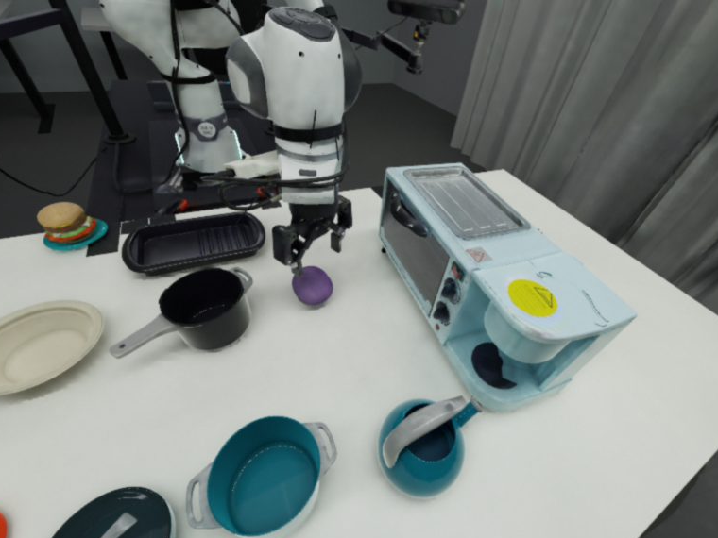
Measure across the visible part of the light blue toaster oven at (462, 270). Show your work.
Actual size ≈ 46.2 cm
Edges: (382, 198), (576, 373)
Apparent size = √((576 − 382)² + (373 − 198)²) = 261 px
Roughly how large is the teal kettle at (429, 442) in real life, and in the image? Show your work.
Actual size ≈ 11.5 cm
Edges: (380, 425), (465, 455)
Apparent size = √((465 − 380)² + (455 − 425)²) = 90 px
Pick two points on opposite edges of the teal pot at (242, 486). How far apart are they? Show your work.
Actual size ≈ 11.8 cm
Edges: (209, 464), (318, 489)
Apparent size = √((318 − 209)² + (489 − 464)²) = 112 px
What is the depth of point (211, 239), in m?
0.70
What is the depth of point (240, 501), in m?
0.38
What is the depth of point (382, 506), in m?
0.40
